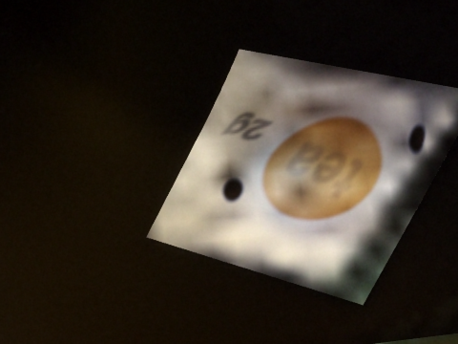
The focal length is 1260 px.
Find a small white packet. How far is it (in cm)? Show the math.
Location: (287, 155)
Opposite edges: (209, 113), (413, 214)
Size in the image = √((413 - 209)² + (214 - 113)²) = 228 px
Physical size ≈ 8.2 cm
Depth = focal length · physical size / size in the image = 1260 · 8.2 / 228 = 45.3 cm
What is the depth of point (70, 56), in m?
0.463
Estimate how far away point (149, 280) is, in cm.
42.0
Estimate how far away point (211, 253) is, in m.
0.425
